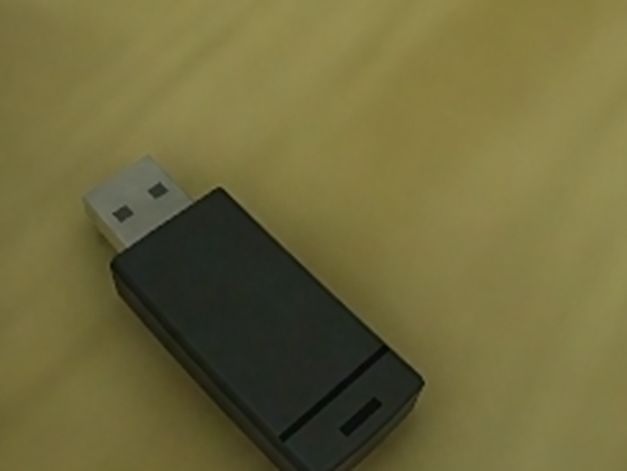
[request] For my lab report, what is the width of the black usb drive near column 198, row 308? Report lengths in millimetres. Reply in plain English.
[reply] Maybe 20 mm.
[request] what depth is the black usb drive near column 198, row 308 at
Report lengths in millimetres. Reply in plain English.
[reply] Close to 94 mm.
